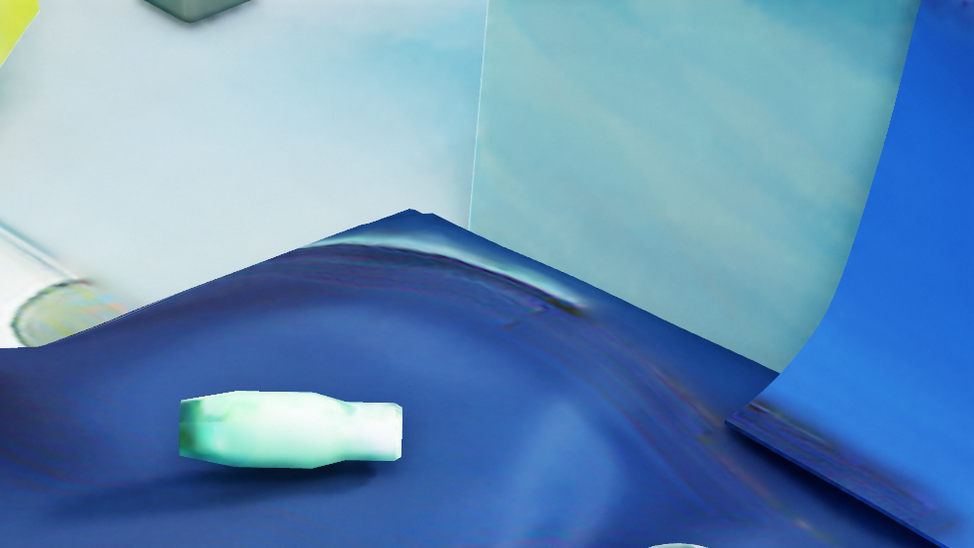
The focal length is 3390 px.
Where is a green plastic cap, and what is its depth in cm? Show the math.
Position in the image: (345, 428)
Endpoints: (179, 427), (401, 432)
Span in pixels = sqrt((401 - 179)^2 + (432 - 427)^2) = 222 px
Actual span: about 3.1 cm
Depth = focal length * actual span / span in pixels = 3390 * 3.1 / 222 = 47.3 cm
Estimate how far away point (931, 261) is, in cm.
49.5
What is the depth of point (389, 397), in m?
0.501
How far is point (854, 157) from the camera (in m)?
0.531
